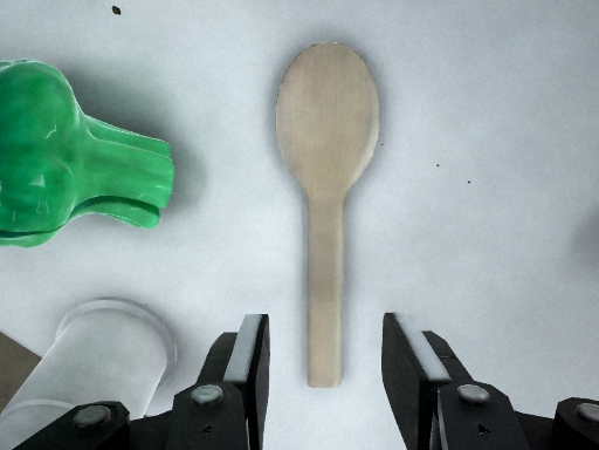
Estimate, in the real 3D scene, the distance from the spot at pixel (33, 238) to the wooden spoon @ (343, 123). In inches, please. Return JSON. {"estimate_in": 4}
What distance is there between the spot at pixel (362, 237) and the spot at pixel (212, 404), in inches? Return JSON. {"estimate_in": 4}
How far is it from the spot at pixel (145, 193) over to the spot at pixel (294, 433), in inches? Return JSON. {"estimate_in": 5}
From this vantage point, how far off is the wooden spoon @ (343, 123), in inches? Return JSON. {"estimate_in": 6}
